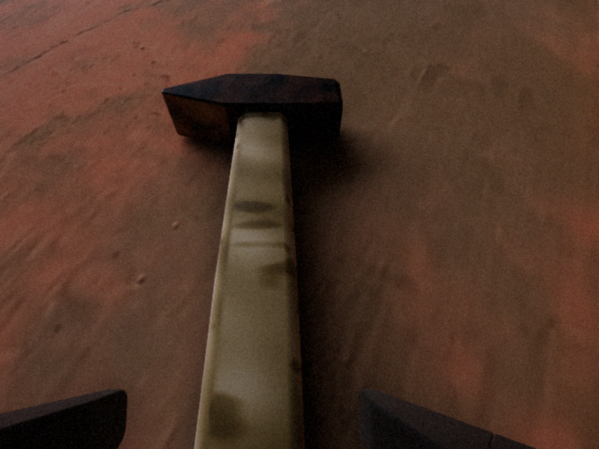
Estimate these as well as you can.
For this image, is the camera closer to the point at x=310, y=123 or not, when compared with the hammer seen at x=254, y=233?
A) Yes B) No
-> B) No
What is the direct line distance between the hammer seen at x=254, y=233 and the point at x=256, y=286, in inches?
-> 0.7 in.
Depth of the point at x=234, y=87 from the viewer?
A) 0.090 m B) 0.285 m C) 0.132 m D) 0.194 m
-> C) 0.132 m
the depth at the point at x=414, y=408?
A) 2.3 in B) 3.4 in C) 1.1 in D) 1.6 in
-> A) 2.3 in
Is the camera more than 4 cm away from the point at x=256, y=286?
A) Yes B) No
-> A) Yes
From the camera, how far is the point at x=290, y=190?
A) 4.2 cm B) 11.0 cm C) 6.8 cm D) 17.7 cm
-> B) 11.0 cm
